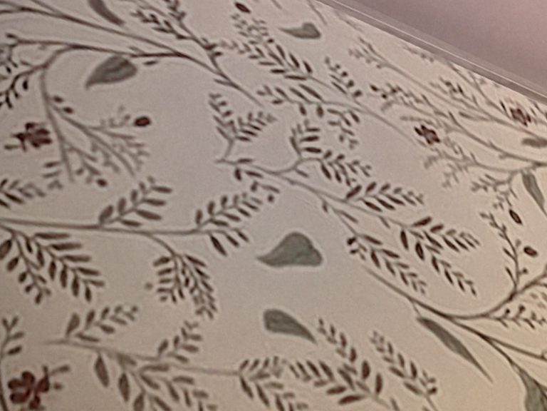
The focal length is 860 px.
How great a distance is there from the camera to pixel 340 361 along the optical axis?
1.129ft

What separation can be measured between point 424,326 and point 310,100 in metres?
0.138

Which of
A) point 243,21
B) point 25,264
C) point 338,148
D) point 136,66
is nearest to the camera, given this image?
point 25,264

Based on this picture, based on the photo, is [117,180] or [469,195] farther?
[469,195]

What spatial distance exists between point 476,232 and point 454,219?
0.045ft

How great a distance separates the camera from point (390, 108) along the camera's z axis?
0.477 meters

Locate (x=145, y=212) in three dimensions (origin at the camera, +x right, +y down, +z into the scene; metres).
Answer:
(-0.052, 0.003, 0.350)

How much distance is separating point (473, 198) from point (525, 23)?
0.162 metres

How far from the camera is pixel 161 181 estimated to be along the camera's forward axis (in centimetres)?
36.5

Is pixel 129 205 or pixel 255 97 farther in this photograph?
pixel 255 97

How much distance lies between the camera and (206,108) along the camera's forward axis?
1.341 feet

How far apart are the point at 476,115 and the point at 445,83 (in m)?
0.028

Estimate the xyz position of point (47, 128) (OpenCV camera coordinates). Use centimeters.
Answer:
(-9.3, -3.2, 35.7)

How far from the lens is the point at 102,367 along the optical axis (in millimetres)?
297

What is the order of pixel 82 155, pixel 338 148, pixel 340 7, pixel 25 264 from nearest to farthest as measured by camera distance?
pixel 25 264 → pixel 82 155 → pixel 338 148 → pixel 340 7

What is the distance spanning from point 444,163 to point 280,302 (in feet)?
0.522

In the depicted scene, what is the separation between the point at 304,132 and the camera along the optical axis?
16.91 inches

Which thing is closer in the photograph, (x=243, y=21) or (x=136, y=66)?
(x=136, y=66)

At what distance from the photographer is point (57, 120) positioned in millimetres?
362

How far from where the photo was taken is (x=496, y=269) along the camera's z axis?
1.398 ft

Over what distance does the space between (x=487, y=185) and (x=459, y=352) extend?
0.126m

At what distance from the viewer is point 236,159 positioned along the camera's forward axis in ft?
1.295

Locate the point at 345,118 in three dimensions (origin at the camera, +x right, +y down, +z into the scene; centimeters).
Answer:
(3.8, -4.6, 45.2)
